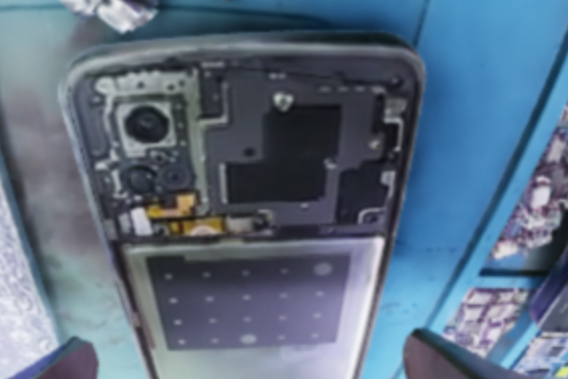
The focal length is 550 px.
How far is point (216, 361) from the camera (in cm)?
17.0
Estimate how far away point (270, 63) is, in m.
0.099
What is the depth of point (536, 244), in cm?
14.2
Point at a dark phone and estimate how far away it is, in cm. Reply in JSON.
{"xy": [262, 331], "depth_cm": 15.8}
